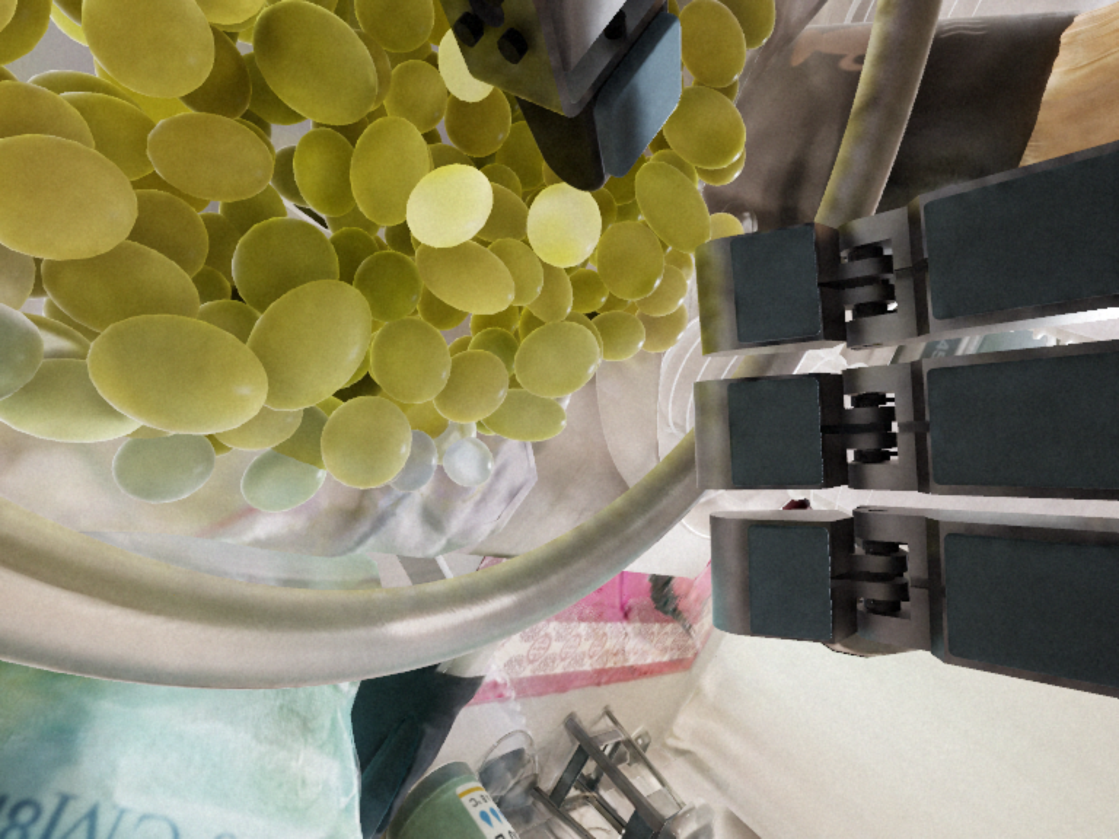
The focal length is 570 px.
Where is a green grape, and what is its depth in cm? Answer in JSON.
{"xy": [563, 207], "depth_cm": 13.5}
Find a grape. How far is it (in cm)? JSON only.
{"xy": [41, 206], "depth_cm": 6.9}
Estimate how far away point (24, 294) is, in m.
0.079
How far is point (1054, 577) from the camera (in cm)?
9.3
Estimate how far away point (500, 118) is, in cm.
14.7
